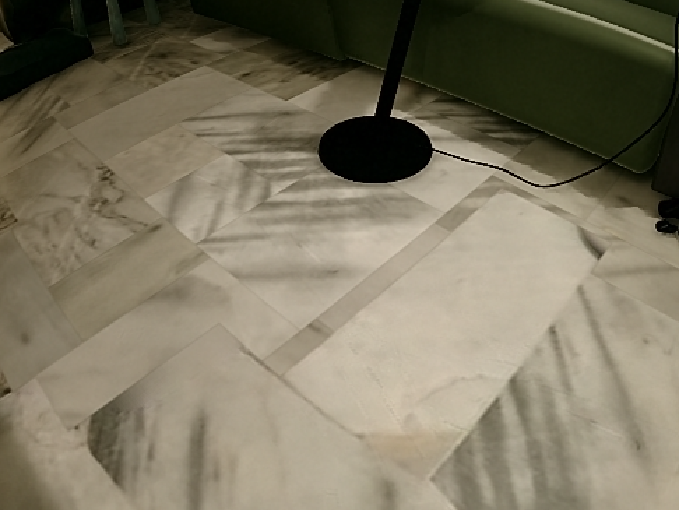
Prompt: Depth reading at the fan at pixel (x=376, y=147), in mm?
Response: 1337 mm.

Prompt: What's the 3D distance the spot at pixel (x=62, y=464) to the fan at pixel (x=376, y=147), in mm?
Response: 1004 mm.

Prompt: Not the pixel distance, the real one: how far is the spot at pixel (x=113, y=506) from the spot at pixel (x=253, y=108), in mm?
Response: 1194 mm.

Prompt: The spot at pixel (x=62, y=464) closer than the spot at pixel (x=653, y=144)? Answer yes or no.
Response: Yes.

Prompt: Which lies at the greater depth: the spot at pixel (x=412, y=146) or the spot at pixel (x=113, y=506)?
Response: The spot at pixel (x=412, y=146).

Prompt: Give me the depth of the spot at pixel (x=384, y=322). (Unit: mm)
Response: 978 mm.

Prompt: How far is it from the spot at pixel (x=653, y=144) over to the spot at pixel (x=384, y=322), in mm?
Response: 754 mm.

Prompt: Length of the straight line joining the spot at pixel (x=412, y=146) and the spot at pixel (x=329, y=187), in mm?
Response: 252 mm.

